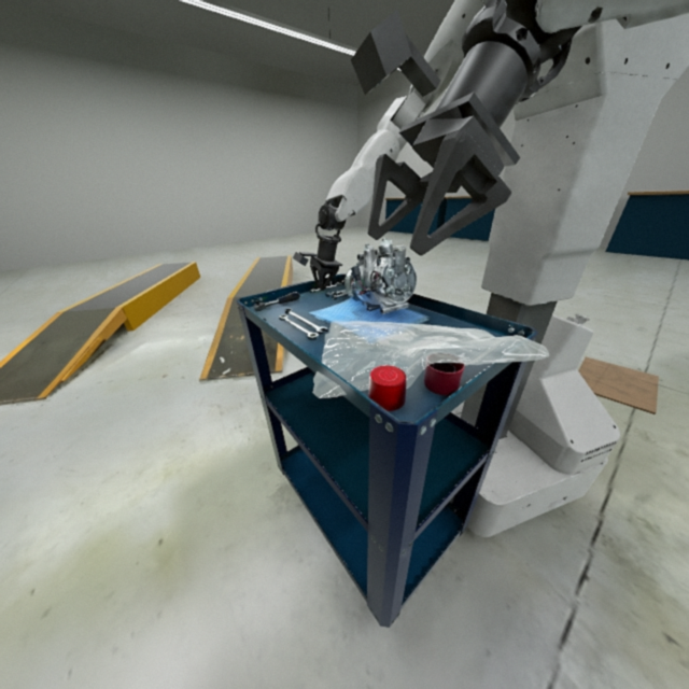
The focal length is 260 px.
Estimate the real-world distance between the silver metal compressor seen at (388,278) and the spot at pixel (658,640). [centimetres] 117.6 cm
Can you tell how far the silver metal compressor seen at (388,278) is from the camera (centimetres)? 58.7 cm
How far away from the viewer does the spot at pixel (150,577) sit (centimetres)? 84.7 cm
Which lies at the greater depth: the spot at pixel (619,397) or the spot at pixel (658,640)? The spot at pixel (619,397)
